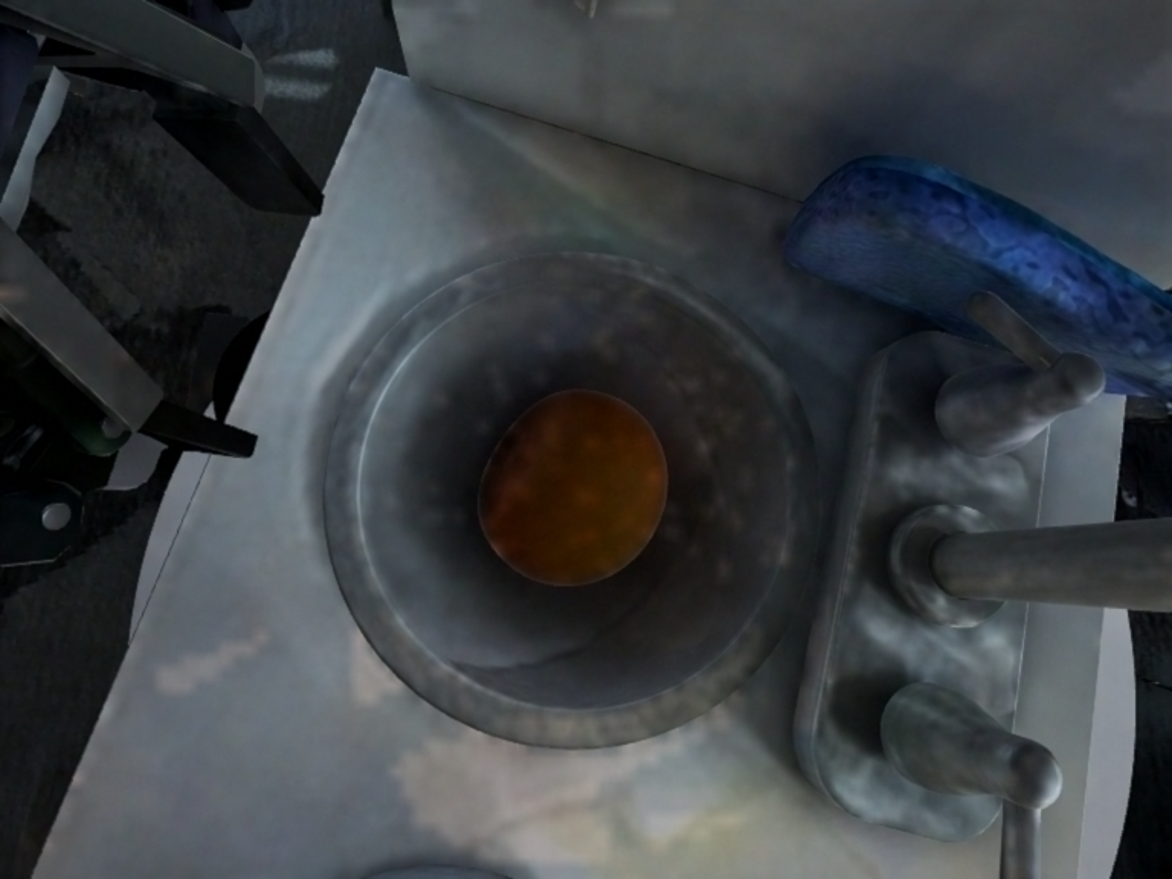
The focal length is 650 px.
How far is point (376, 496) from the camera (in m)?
0.224
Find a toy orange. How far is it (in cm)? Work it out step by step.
Pixel: (563, 461)
Edges: (530, 578), (619, 399)
Size in pixels = √((619 − 530)² + (578 − 399)²) = 200 px
True size ≈ 7.0 cm
Distance from the camera = focal length × true size ÷ size in pixels = 650 × 7.0 ÷ 200 = 22.8 cm
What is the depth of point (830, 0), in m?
0.169
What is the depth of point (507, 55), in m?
0.218
